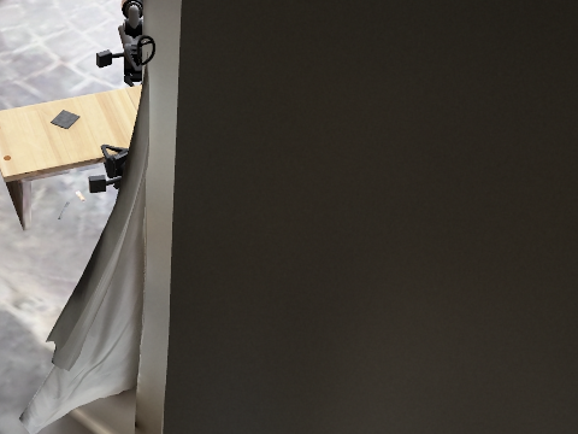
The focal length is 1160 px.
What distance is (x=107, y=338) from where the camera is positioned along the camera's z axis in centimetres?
203.3

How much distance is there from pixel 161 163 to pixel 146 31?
0.244 m

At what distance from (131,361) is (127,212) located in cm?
54.8

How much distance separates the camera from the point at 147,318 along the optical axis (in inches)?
84.63

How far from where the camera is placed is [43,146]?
9.560 feet

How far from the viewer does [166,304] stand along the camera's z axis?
2.079 meters

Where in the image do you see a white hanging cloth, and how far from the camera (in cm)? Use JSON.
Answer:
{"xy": [84, 351], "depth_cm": 202.2}

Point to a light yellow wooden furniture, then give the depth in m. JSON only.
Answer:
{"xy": [23, 140], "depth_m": 2.924}

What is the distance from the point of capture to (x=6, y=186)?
3176 millimetres

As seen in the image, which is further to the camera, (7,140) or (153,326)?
(7,140)

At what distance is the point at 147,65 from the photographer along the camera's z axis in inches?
66.83

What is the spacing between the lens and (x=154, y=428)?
238.6cm

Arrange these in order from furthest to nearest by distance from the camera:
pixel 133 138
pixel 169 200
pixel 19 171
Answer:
1. pixel 19 171
2. pixel 169 200
3. pixel 133 138

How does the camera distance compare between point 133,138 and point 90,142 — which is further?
point 90,142

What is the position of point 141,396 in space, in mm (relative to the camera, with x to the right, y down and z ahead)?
(-299, 362, 2338)

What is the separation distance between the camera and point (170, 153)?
1.818 m

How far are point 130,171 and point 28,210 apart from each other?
1388 mm

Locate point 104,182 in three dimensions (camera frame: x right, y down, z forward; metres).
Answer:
(-0.454, -0.084, 2.833)

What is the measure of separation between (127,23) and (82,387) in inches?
53.44
